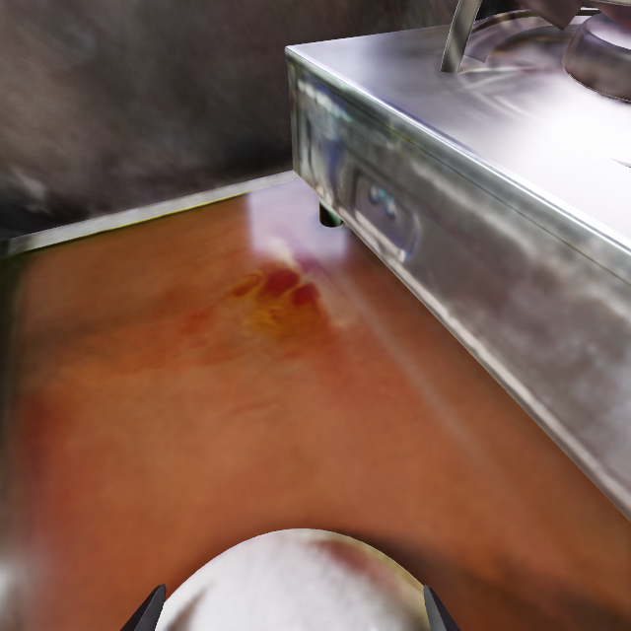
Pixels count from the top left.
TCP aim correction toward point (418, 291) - 6.3 centimetres right, 7.7 centimetres up
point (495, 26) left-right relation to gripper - right
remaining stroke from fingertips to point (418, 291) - 9.4 centimetres
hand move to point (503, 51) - 12.6 centimetres right, 22.3 centimetres up, 14.9 centimetres forward
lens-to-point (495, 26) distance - 20.9 centimetres
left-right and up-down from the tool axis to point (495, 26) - 12.7 centimetres right, 24.7 centimetres up
